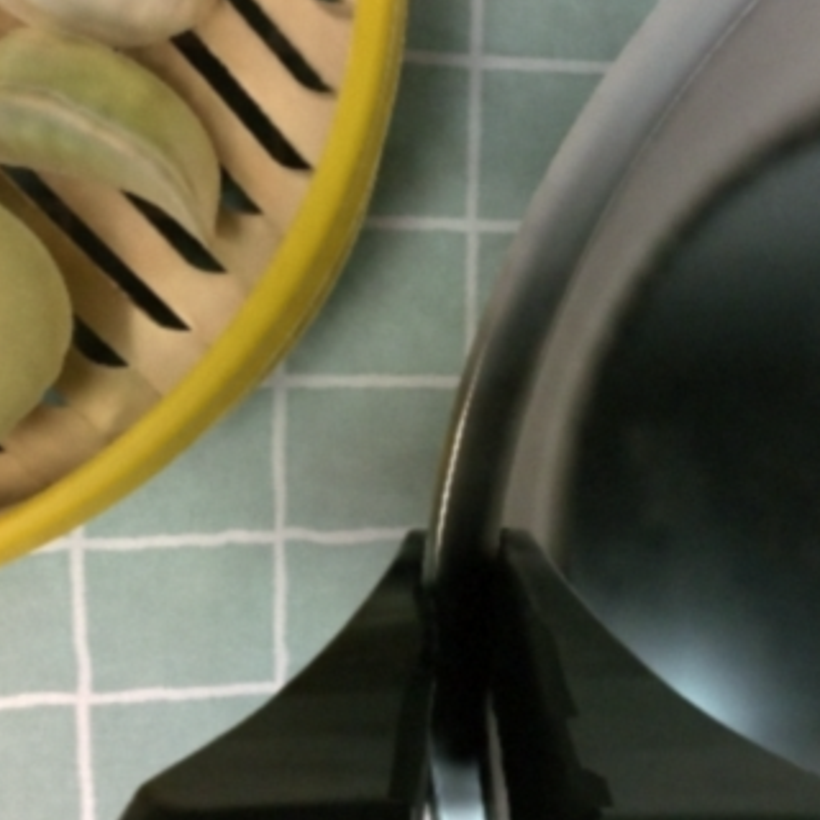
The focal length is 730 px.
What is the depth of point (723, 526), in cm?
17.8
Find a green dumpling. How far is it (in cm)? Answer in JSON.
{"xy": [85, 106], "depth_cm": 11.9}
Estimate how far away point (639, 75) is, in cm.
9.0
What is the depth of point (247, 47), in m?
0.146
